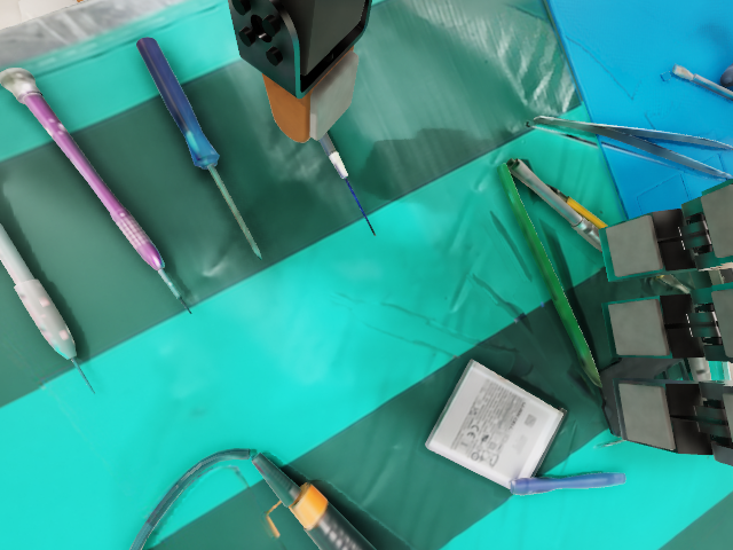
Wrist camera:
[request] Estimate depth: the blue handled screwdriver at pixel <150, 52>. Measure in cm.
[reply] 14.8
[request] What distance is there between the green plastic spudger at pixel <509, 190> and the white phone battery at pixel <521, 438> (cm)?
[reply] 13.8
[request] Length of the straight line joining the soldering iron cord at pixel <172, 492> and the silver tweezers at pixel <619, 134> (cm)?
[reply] 29.4
